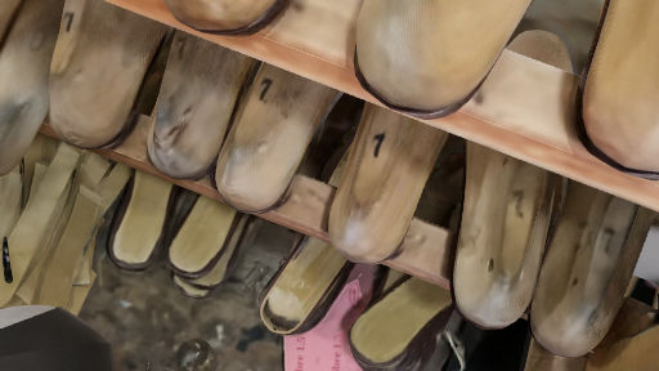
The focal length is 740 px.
Quick one: depth of point x=45, y=43? -> 546 mm.
How far is the tan strip seen at x=64, y=277 from point x=112, y=102? -> 273 mm.
Estimate how far from the lens the tan strip seen at x=64, y=277 is. -> 734 mm.
Tell me: point x=597, y=242 or point x=500, y=50, which is nearer the camera? -> Point x=500, y=50.
